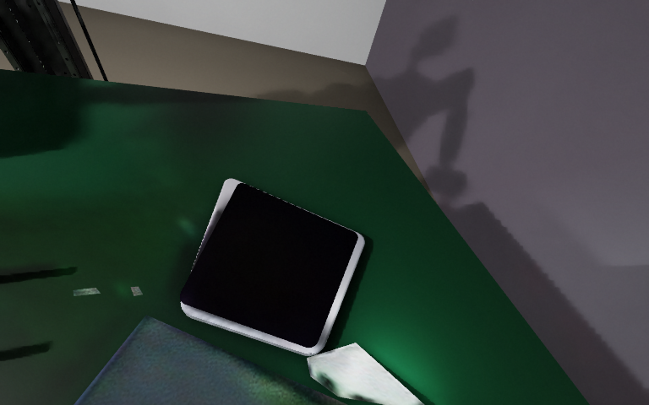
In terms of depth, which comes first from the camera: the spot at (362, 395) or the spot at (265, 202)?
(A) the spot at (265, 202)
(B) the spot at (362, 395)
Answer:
B
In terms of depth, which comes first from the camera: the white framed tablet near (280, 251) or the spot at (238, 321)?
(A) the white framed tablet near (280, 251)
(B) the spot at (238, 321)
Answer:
B
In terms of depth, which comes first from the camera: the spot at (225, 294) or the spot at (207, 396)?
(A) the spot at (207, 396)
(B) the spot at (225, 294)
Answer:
A
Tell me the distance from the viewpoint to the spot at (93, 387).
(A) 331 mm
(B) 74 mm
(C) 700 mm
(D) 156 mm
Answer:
D
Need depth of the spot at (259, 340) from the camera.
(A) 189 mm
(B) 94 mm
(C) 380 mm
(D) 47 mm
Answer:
A
